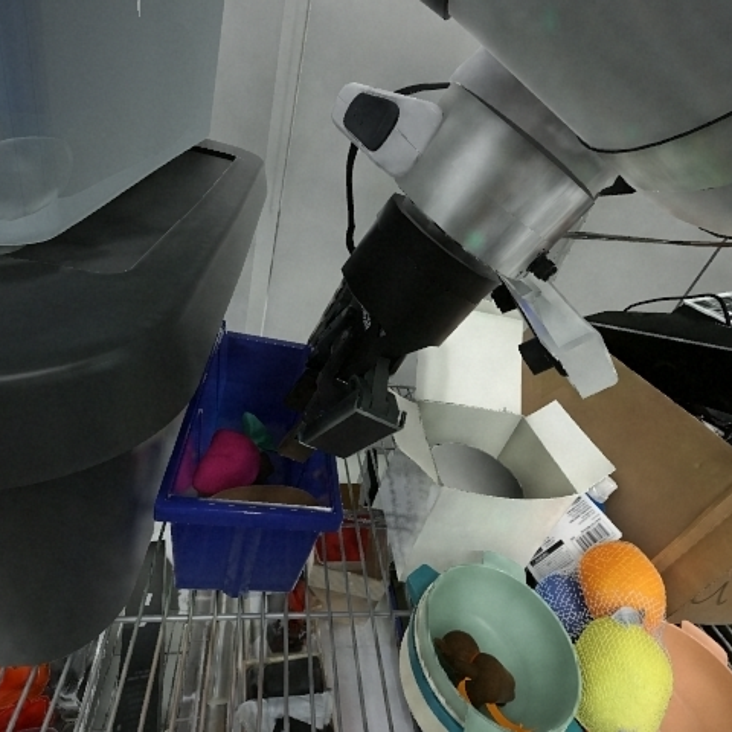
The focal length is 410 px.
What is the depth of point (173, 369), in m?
0.178
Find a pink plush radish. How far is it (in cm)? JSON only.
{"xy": [231, 462], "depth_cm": 39.6}
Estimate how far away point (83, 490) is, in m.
0.208
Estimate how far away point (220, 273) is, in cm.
25.8
